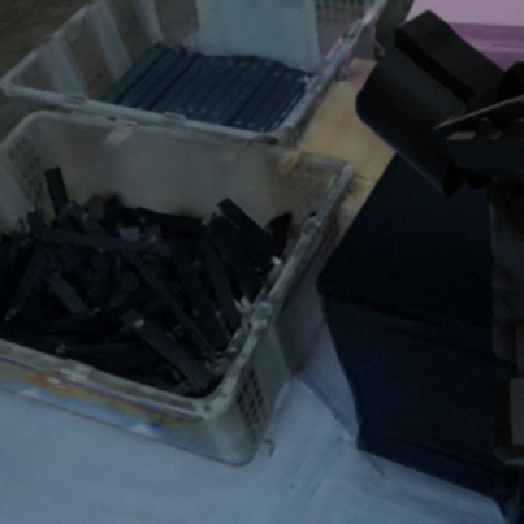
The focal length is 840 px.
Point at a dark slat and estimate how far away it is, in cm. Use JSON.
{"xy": [109, 242], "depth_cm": 101.4}
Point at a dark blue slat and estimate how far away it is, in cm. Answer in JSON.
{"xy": [251, 66], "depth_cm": 136.0}
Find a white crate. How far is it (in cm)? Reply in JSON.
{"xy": [104, 39], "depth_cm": 135.6}
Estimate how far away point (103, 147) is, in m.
1.113
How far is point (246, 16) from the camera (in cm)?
133.1
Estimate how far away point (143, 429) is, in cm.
91.7
